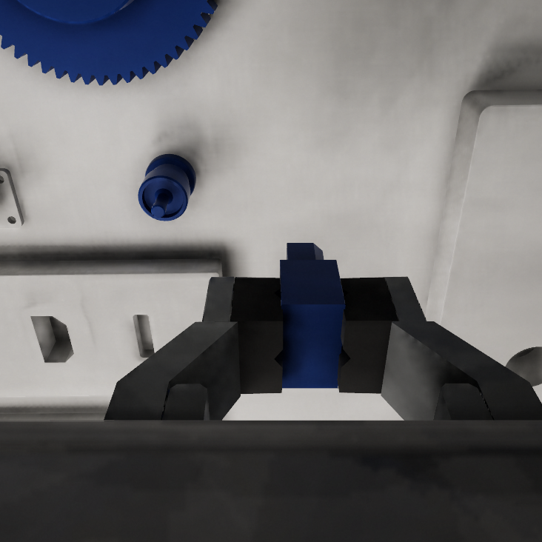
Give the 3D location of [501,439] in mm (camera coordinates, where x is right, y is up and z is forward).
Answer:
(27, -19, 63)

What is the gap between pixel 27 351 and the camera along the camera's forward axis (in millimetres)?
173

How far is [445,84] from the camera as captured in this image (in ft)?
0.449

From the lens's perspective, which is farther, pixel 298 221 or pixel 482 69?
pixel 298 221

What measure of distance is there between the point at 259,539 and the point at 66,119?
0.122 metres

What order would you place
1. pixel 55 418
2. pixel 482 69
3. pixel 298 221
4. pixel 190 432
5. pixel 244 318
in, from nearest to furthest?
pixel 190 432, pixel 244 318, pixel 482 69, pixel 298 221, pixel 55 418

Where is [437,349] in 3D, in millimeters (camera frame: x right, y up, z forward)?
(27, -13, 89)

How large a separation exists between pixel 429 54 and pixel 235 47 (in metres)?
0.047

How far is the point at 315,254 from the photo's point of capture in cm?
11.9

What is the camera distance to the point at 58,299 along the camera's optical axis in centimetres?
16.2

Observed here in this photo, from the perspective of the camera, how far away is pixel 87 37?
12.1 centimetres

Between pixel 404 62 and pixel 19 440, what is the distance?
0.387 ft

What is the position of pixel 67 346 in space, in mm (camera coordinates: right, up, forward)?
(-68, -25, 182)

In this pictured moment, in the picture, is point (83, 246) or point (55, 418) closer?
point (83, 246)

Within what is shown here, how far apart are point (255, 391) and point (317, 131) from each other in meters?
0.073

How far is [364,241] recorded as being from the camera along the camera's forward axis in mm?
161

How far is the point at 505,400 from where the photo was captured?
0.078 metres

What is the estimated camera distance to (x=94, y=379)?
0.179 meters

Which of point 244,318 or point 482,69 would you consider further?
point 482,69

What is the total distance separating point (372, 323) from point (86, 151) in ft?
0.306

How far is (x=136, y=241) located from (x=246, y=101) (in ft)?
0.173

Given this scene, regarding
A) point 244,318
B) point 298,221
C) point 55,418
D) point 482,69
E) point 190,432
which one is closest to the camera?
point 190,432

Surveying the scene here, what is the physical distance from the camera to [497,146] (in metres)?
0.131
